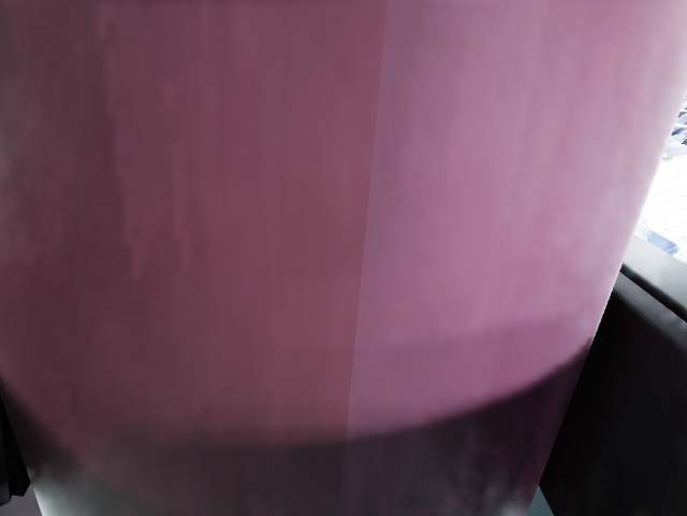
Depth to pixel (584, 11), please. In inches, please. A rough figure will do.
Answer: approx. 1 in
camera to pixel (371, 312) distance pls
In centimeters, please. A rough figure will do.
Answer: approx. 3 cm
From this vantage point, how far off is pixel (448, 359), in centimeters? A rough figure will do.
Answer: approx. 4 cm
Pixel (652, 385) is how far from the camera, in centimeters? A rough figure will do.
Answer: approx. 5 cm
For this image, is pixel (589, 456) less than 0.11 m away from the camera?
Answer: yes
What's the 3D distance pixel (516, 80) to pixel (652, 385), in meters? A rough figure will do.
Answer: approx. 0.03 m
